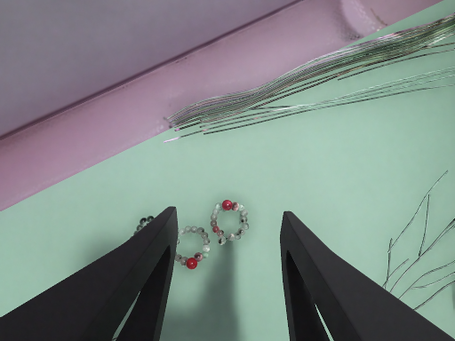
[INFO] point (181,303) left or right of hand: Left.
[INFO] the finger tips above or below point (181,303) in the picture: Above.
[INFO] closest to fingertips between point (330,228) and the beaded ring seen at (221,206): The beaded ring seen at (221,206).
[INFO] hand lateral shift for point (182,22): 3.1 cm to the left.
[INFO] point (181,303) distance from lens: 18.8 cm.
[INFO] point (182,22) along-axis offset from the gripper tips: 10.8 cm.
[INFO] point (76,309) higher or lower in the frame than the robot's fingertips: Lower.
